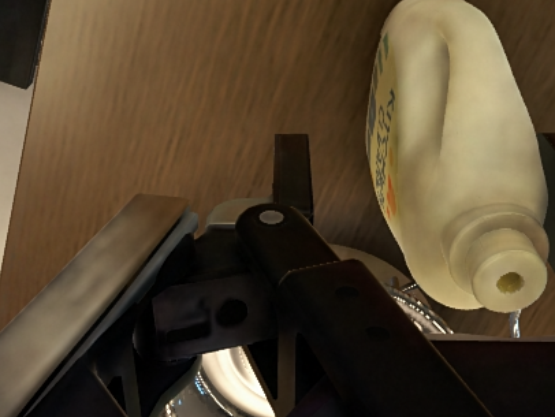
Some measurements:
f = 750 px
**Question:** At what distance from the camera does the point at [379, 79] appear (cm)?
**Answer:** The distance from the camera to the point at [379, 79] comes out to 19.7 centimeters.

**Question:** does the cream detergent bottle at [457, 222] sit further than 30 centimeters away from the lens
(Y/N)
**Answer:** N

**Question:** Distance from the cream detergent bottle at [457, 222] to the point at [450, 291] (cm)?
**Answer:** Going straight from the point at [450, 291] to the cream detergent bottle at [457, 222] covers 2.0 centimeters.

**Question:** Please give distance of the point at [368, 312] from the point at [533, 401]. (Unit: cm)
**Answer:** distance from the point at [368, 312] to the point at [533, 401] is roughly 2.2 centimeters

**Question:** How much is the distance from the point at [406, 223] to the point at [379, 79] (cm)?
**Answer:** A straight line from the point at [406, 223] to the point at [379, 79] would be 5.0 centimeters long.

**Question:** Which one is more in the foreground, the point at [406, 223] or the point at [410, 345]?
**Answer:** Between the point at [406, 223] and the point at [410, 345], the one that comes first in depth is the point at [410, 345].

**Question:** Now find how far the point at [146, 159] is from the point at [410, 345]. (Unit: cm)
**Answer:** Going straight from the point at [410, 345] to the point at [146, 159] covers 15.5 centimeters.

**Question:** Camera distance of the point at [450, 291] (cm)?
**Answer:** From the viewpoint of this photo, the point at [450, 291] is 15.7 centimeters away.

